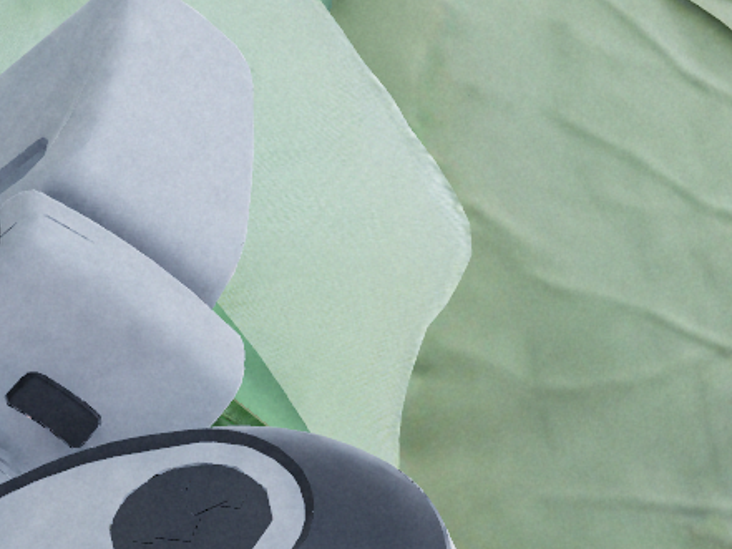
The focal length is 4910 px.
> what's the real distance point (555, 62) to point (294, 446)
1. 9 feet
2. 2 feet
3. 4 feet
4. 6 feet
2
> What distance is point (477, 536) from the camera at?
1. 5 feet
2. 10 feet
1
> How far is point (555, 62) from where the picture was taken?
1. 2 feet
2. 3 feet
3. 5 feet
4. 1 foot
3
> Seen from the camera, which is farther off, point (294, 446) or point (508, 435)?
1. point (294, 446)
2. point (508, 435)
2
